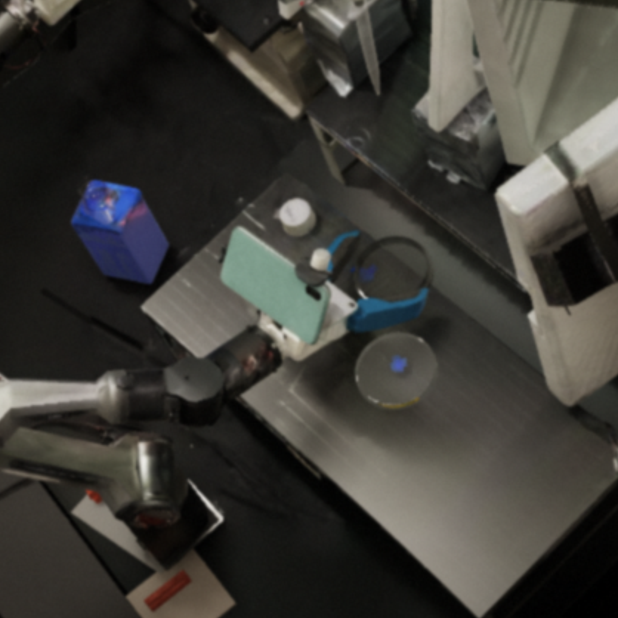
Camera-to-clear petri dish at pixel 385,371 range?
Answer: 2.27 metres
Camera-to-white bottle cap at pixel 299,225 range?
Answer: 2.38 metres
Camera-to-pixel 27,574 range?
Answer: 2.45 metres
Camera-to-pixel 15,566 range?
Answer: 2.46 metres
